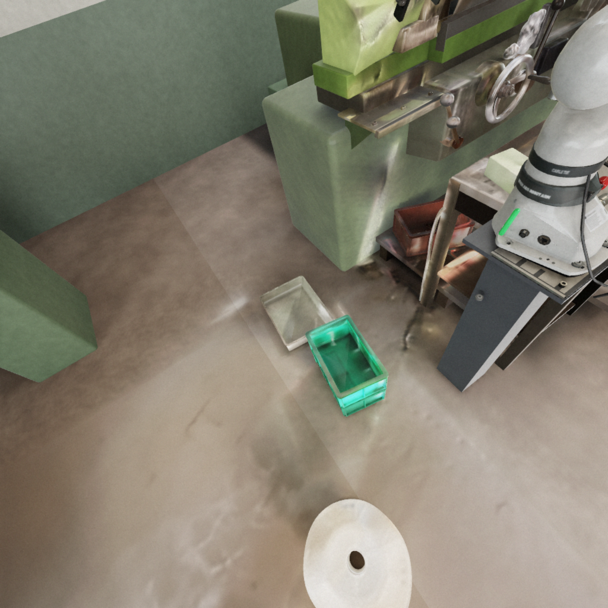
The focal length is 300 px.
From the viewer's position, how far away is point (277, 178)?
94.29 inches

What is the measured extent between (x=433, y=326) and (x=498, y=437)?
0.52m

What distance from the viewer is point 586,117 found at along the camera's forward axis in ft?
1.57

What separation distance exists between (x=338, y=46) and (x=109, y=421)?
1813 millimetres

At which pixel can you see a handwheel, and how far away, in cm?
(500, 84), 101.6 cm

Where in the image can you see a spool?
(382,578)

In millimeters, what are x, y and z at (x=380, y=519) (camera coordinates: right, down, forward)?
(240, 673, 939)

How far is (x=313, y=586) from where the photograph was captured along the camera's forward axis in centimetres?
87.9

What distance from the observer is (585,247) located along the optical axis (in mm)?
558

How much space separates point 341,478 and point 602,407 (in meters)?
1.03

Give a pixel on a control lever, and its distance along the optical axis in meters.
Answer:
(556, 3), 1.001 meters

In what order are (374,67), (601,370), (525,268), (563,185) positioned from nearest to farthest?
(563,185)
(525,268)
(374,67)
(601,370)

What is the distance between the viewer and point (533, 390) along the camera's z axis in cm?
122.2

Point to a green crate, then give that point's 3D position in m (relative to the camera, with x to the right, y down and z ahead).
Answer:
[338,355], at (0.149, 0.223, 1.292)

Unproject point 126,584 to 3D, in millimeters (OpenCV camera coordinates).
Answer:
(-644, 1019, 1094)

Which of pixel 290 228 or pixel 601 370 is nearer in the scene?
pixel 601 370

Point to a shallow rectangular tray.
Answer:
(303, 310)

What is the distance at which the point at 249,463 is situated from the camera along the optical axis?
125.3cm

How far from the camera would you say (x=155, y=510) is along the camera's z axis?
3.980 ft

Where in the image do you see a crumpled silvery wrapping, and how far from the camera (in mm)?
(526,35), 1055 mm

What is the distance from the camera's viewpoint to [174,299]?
1.85m

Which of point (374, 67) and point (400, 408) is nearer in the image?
point (374, 67)

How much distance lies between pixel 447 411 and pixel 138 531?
131.7 centimetres
